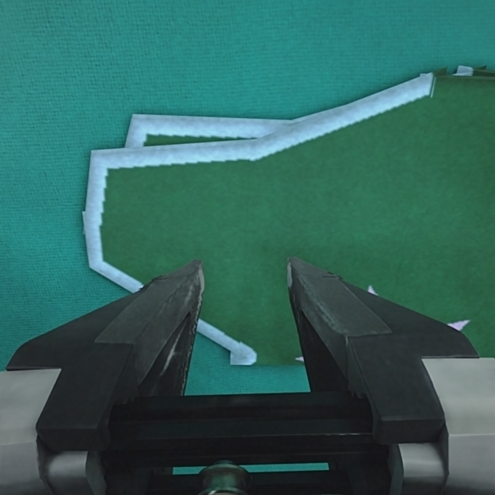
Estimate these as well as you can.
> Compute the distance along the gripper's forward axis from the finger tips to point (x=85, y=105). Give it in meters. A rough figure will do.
0.05m along the approach axis.
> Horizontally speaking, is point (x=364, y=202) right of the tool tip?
Yes
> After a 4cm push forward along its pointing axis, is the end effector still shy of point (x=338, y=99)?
Yes
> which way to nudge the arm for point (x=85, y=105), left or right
The answer is left.
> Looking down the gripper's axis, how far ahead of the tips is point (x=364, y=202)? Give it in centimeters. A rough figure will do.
It's 4cm.
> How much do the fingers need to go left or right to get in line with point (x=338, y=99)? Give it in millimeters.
Around 42mm right.
